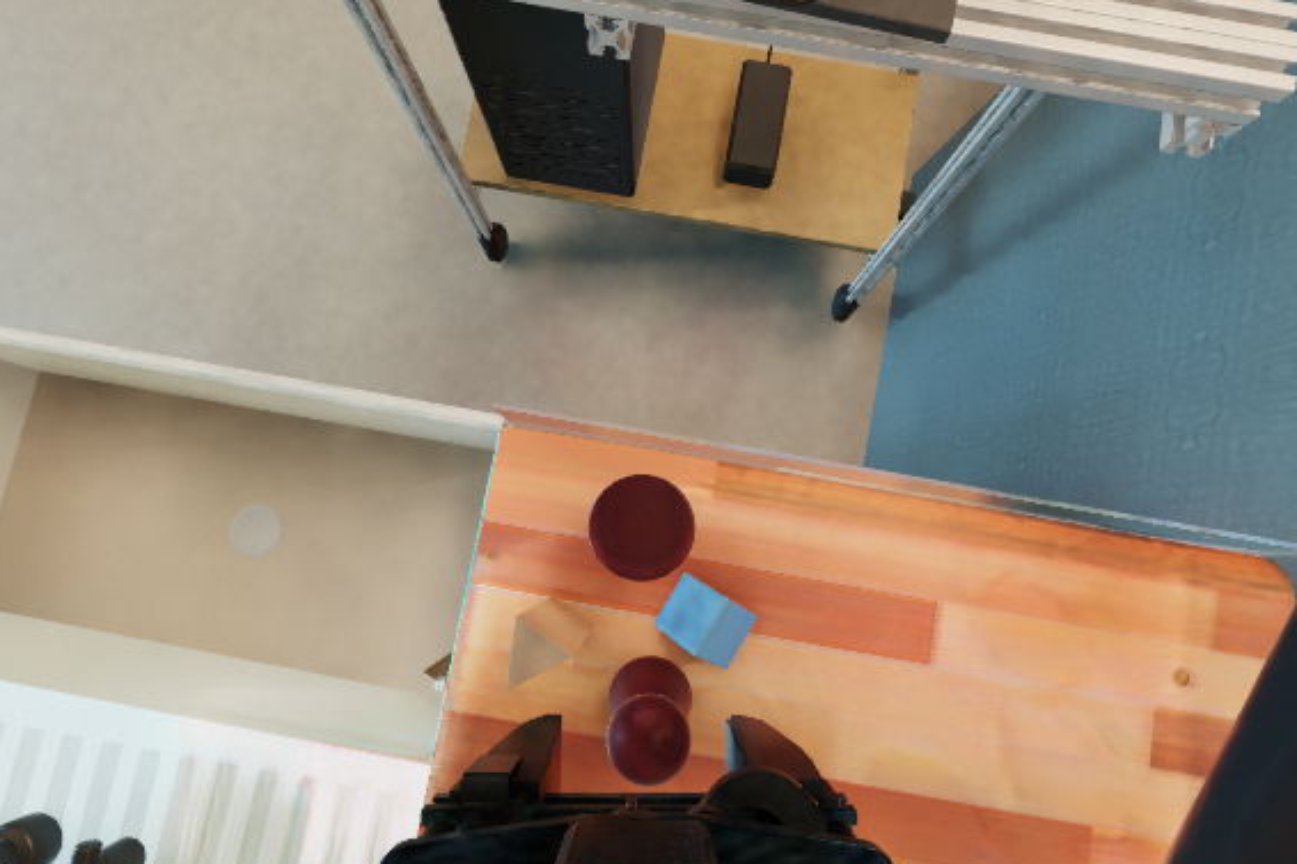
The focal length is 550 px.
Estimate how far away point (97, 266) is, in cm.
83.6
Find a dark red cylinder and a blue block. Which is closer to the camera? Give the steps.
Dark red cylinder: at (658, 535), depth ≈ 20.9 cm
Blue block: at (686, 615), depth ≈ 25.4 cm
Comparison: 20.9 < 25.4
Closer: dark red cylinder
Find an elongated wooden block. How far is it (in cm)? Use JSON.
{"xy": [562, 635], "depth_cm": 20.6}
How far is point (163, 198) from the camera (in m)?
0.848
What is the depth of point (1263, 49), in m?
0.230
